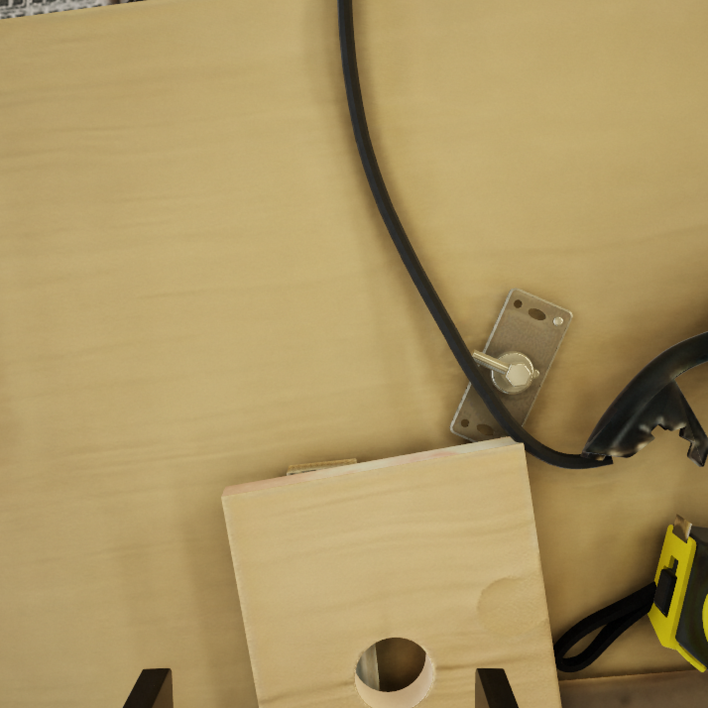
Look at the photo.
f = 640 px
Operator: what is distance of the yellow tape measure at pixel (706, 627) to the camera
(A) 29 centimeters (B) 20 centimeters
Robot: A
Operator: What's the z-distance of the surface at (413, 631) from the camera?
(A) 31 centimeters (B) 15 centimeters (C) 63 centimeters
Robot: A
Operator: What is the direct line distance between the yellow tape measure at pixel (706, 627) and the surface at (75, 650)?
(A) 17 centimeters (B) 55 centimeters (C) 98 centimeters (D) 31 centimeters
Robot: D
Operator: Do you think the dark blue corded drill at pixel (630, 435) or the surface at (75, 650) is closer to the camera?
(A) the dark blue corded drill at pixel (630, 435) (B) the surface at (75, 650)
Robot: A
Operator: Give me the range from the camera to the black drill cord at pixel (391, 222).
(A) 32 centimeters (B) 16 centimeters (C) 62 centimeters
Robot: A
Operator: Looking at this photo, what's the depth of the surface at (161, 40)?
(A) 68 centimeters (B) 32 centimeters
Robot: B
